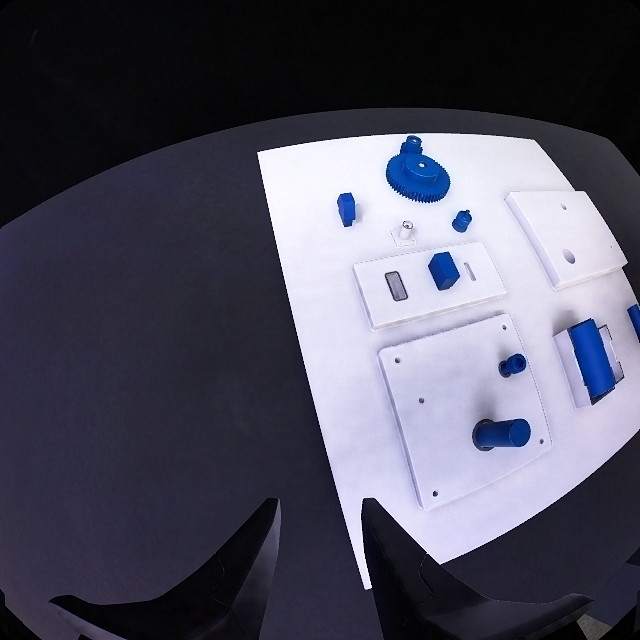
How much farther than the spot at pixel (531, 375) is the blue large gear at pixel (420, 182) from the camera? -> 5.9 cm
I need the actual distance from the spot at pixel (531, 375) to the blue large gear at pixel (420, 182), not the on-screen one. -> 18.6 cm
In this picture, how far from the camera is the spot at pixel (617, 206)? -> 28.5 cm
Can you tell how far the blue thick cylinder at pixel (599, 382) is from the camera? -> 16.2 cm
